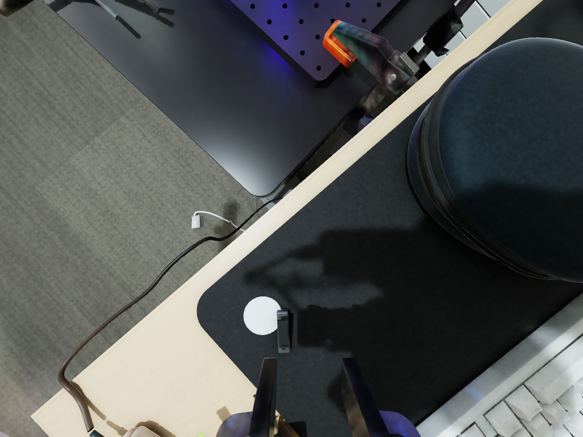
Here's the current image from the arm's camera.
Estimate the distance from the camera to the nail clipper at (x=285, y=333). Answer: About 171 mm.
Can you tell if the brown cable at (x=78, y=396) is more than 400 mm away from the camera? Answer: No.
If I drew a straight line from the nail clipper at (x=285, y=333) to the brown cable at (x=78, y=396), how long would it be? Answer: About 209 mm.
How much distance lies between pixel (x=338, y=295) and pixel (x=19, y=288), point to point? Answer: About 1562 mm.
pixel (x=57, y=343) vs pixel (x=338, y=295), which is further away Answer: Pixel (x=57, y=343).
